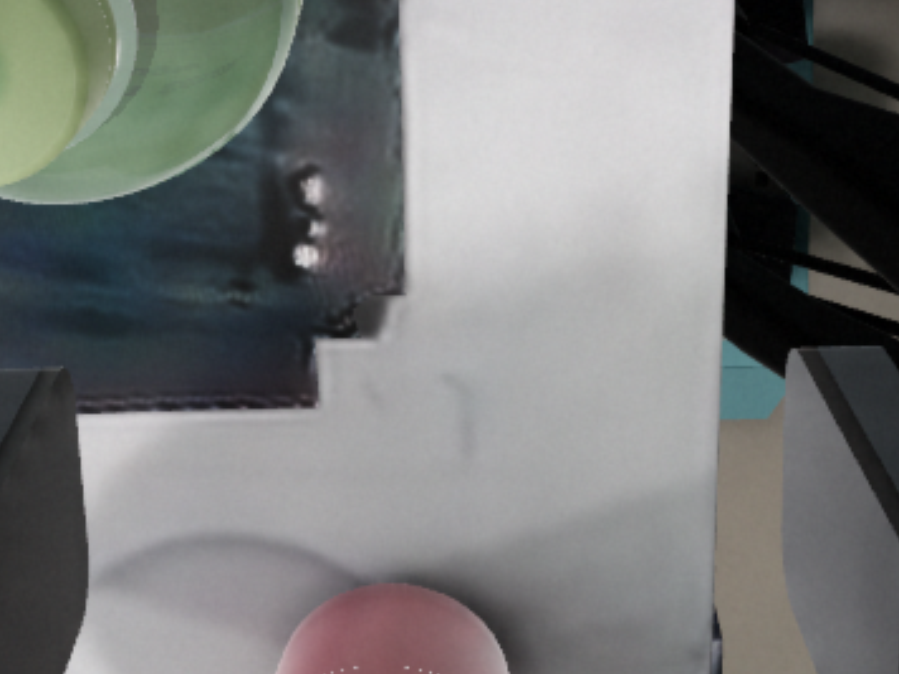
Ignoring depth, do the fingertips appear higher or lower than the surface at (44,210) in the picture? lower
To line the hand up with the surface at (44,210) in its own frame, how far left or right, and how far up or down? left 90 mm and down 70 mm
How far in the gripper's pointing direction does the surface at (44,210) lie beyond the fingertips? about 295 mm
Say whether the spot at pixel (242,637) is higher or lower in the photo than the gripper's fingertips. lower
